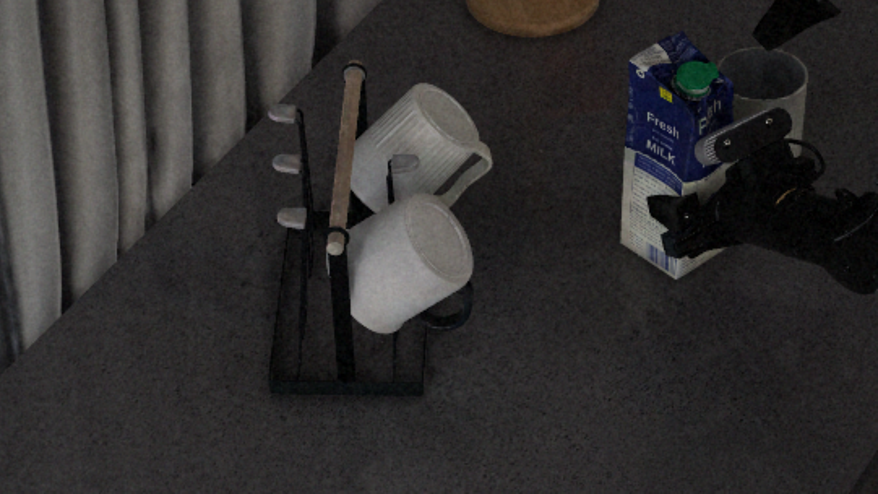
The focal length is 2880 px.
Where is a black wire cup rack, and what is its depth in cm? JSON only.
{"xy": [289, 163], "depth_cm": 240.1}
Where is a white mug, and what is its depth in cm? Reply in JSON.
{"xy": [406, 260], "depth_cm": 231.2}
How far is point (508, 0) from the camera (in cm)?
282.9
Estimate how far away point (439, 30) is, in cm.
281.8
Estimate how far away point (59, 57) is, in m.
2.395
